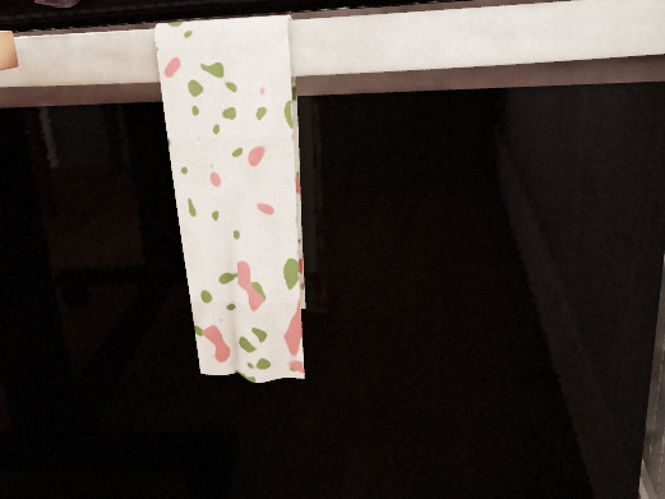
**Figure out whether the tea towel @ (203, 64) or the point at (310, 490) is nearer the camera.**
The tea towel @ (203, 64).

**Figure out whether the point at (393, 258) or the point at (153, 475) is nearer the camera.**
The point at (393, 258).

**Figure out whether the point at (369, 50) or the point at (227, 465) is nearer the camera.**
The point at (369, 50).

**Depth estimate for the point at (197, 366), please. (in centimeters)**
About 74.6 cm.

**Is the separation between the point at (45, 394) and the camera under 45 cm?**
No.

